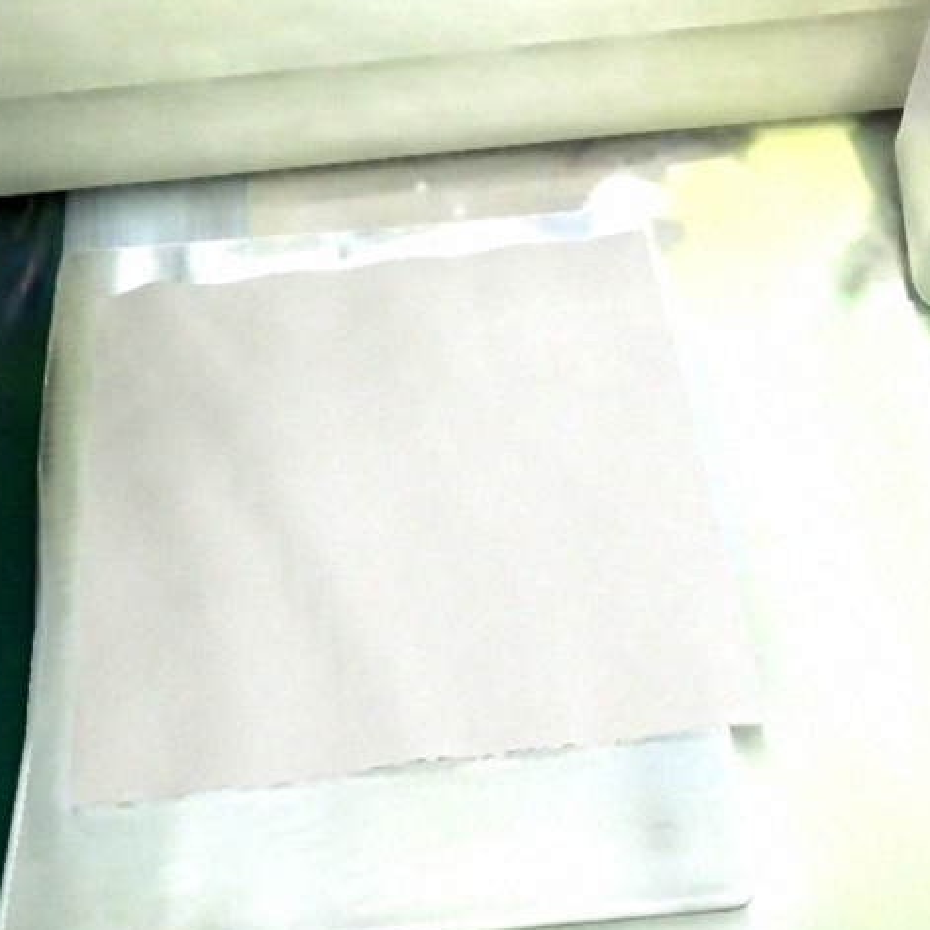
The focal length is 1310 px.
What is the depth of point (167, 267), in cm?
24.2
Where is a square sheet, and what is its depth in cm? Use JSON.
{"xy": [501, 414], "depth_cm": 21.8}
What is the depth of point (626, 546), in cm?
20.3
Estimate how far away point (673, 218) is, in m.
0.248
